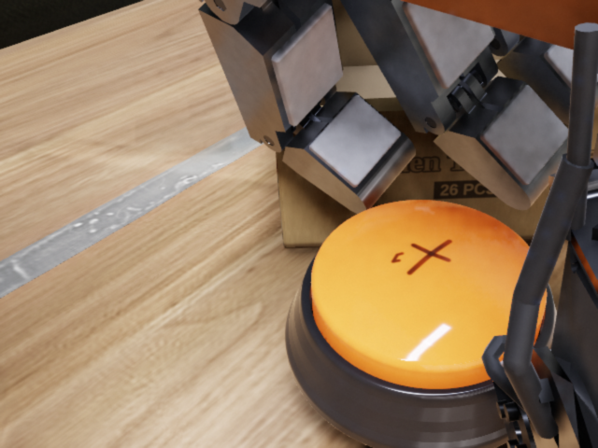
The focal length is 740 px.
Now find how far point (x=159, y=306) is from point (x=462, y=376).
A: 208 mm
B: 320 mm
C: 88 mm
D: 136 mm
D
Which is at less depth: point (x=117, y=0) or point (x=498, y=104)?
A: point (x=117, y=0)
B: point (x=498, y=104)
B
does point (x=249, y=241) sit closer to the lens than point (x=494, y=220) does
A: No
B: Yes
A
Can you estimate how far point (x=498, y=104) is from point (x=249, y=241)?
A: 128 mm
B: 72 mm
A
